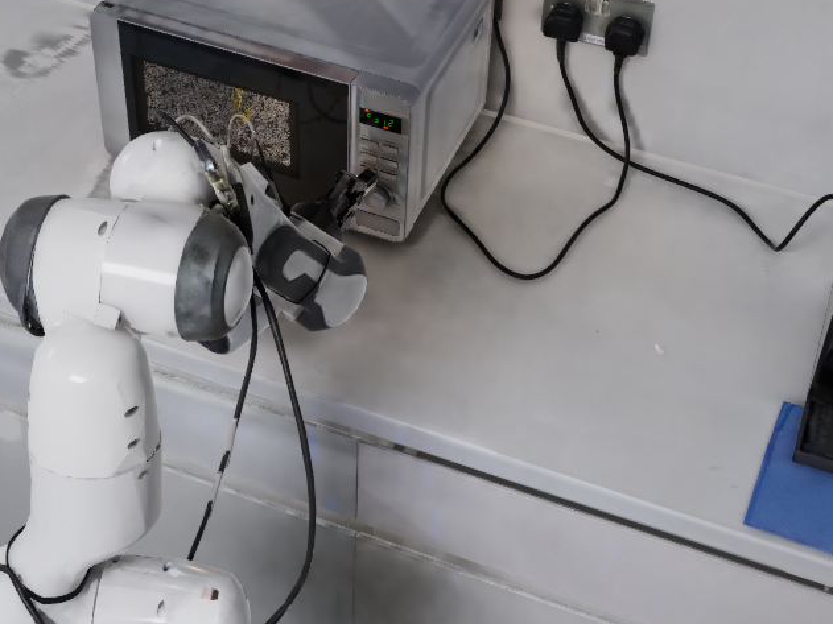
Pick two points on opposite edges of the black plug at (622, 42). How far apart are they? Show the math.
Physical size ≈ 5.2 cm
Opposite edges: (606, 27), (635, 55)
Size in the image = √((635 - 606)² + (55 - 27)²) = 40 px
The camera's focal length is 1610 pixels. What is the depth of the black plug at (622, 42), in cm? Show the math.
Depth = focal length × physical size / size in the image = 1610 × 5.2 / 40 = 209.3 cm
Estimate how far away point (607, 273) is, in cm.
204.2
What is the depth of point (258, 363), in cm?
193.0
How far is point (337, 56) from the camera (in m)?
1.961
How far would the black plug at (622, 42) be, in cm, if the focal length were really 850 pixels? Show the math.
Depth = focal length × physical size / size in the image = 850 × 5.2 / 40 = 110.5 cm
